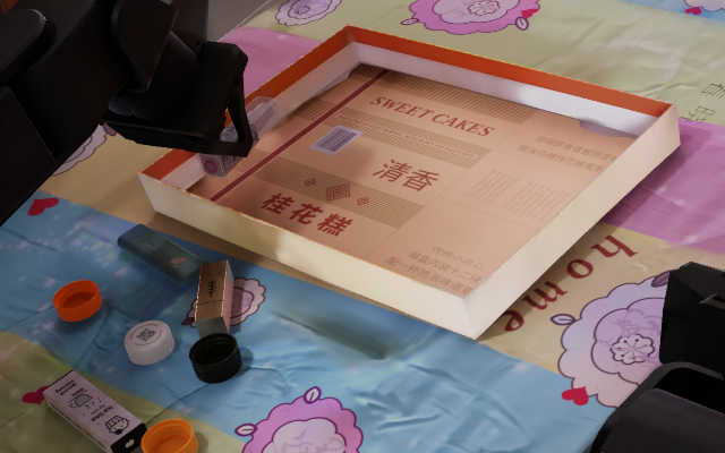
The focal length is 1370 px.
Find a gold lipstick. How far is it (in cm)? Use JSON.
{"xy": [211, 276], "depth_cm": 89.3}
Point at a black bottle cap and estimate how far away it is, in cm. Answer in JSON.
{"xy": [210, 352], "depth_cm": 85.2}
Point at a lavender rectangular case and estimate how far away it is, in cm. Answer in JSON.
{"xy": [118, 436], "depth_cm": 79.2}
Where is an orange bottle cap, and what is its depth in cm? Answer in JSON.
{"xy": [74, 304], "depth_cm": 92.6}
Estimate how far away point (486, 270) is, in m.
0.87
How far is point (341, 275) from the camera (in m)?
0.87
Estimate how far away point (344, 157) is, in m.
1.00
